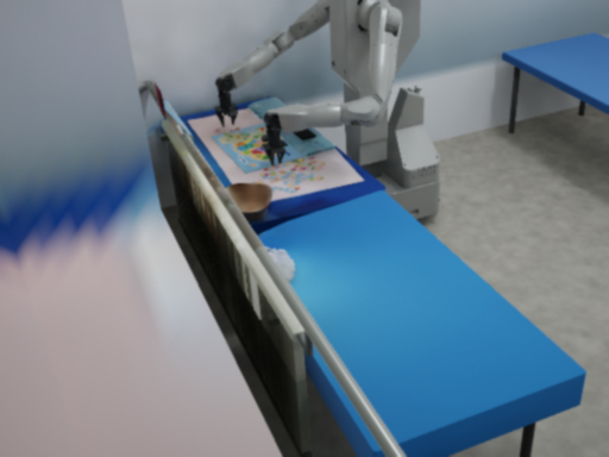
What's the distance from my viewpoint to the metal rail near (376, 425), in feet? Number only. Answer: 5.9
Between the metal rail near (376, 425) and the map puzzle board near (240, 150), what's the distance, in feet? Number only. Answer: 6.8
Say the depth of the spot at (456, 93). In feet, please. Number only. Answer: 15.3
